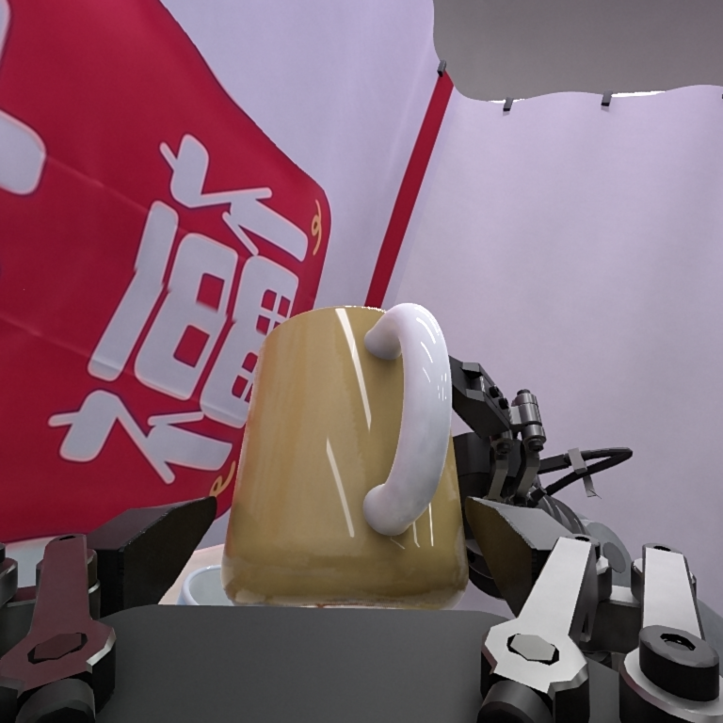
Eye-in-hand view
Q1. In the image from the wrist camera, what shift lines the gripper up on the point at <219, 588>?
A1. left 0.08 m, down 0.09 m

Q2. What is the Euclidean distance from the gripper fingertips to the point at <548, 493>?
A2. 0.25 m

Q3. left/right distance from the fingertips to the point at <616, 660>
A3. right 0.22 m

Q4. In the gripper's own frame, where vertically is the point at <616, 660> compared with the gripper's line of pointing?
A4. down 0.19 m

